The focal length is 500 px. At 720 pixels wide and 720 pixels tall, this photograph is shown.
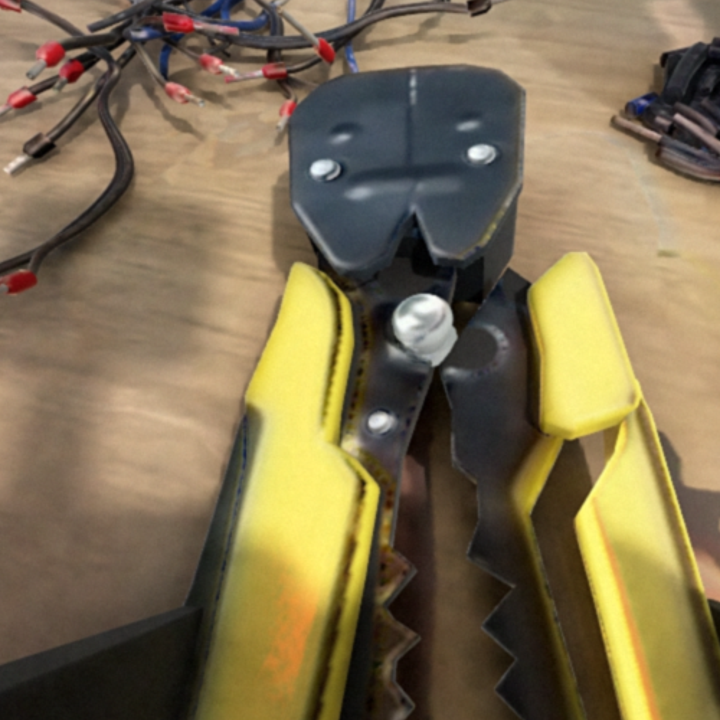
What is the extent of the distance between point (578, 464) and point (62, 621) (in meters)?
0.089

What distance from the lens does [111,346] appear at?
0.121 metres

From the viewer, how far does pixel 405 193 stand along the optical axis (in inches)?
3.52

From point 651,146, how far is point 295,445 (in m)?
0.127

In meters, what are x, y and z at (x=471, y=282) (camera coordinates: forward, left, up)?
(0.091, -0.023, 0.014)

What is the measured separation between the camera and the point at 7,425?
11.5cm

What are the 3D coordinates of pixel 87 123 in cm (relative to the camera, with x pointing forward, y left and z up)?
(17.3, 7.3, 6.8)

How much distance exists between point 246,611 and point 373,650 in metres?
0.017

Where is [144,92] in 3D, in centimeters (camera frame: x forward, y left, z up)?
(17.8, 5.9, 8.1)

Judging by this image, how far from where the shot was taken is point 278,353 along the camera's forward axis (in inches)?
3.28

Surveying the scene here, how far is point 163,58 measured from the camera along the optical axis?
0.184 meters

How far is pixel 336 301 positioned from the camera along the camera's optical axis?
3.41 inches

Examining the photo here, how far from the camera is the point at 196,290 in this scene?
12.6cm

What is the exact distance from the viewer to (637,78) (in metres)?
0.145

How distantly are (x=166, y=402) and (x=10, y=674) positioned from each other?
67mm

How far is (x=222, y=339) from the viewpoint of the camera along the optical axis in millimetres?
117
